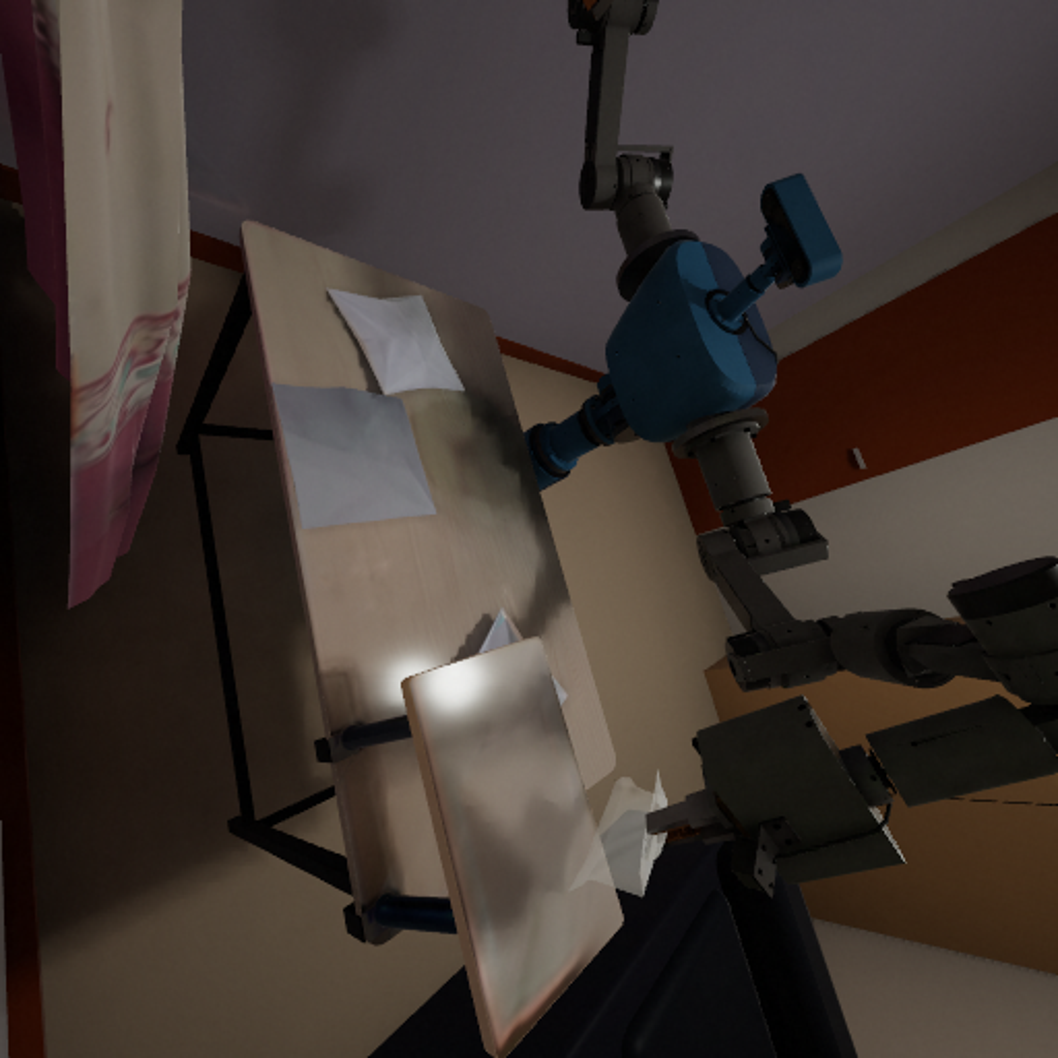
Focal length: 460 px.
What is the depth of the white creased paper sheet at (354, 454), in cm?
72.5
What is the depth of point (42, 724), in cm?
87.7
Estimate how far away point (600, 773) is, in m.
0.821
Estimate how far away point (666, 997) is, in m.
1.113
